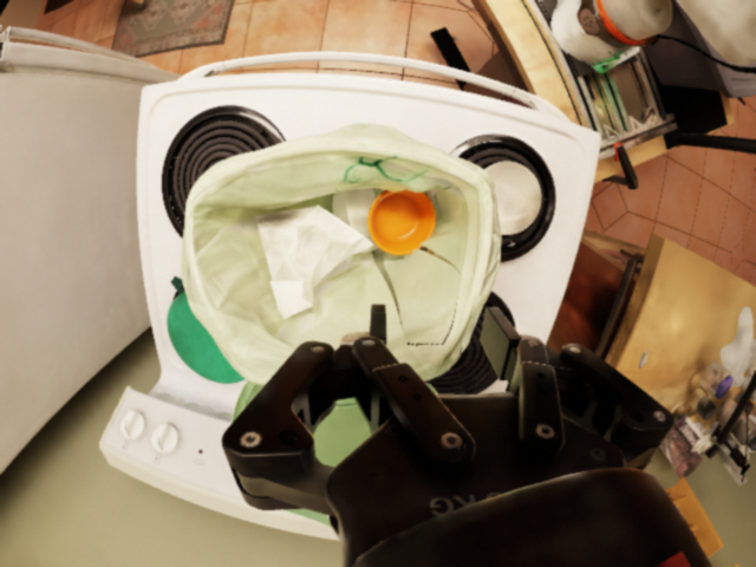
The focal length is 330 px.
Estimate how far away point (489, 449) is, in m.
0.073
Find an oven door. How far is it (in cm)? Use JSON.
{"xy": [204, 72], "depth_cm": 42.9}
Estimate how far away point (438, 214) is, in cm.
37.9
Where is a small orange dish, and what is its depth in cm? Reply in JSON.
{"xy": [406, 225], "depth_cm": 37.1}
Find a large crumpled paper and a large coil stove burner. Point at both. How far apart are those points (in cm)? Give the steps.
Large crumpled paper: pixel (310, 242), depth ≈ 33.1 cm
Large coil stove burner: pixel (220, 154), depth ≈ 42.0 cm
Difference in the image plane ≈ 22.3 cm
Depth difference = 42.0 - 33.1 = 8.9 cm
Total distance = sqrt(difference in the image plane^2 + depth difference^2) = sqrt(22.3^2 + 8.9^2) = 24.0 cm
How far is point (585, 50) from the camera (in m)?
0.399
